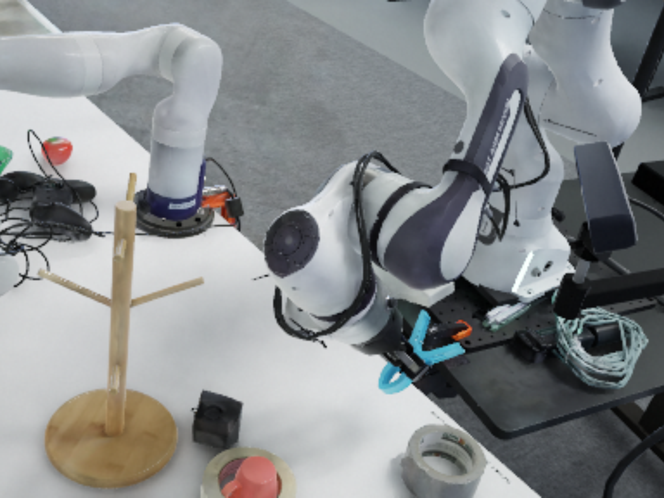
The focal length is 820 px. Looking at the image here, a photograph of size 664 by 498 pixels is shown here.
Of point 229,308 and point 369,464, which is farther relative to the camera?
point 229,308

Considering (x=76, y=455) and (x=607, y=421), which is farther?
(x=607, y=421)

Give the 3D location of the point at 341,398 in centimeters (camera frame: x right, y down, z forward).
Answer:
(1.4, 21.6, 119.3)

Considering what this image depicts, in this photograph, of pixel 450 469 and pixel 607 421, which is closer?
pixel 450 469

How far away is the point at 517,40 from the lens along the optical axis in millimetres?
865

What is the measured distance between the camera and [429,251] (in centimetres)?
80.4

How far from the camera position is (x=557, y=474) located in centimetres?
218.2

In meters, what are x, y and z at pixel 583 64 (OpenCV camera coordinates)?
(0.348, -0.255, 1.149)

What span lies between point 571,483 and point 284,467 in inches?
53.76

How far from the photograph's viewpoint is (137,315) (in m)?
1.263

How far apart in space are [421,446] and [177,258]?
1.799ft

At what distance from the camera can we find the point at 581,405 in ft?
4.150

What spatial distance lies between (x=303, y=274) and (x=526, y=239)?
2.104 ft

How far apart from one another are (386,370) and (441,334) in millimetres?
209

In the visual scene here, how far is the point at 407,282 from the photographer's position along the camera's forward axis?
2.728ft

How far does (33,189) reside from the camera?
1.436 meters

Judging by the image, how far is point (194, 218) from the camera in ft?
4.882
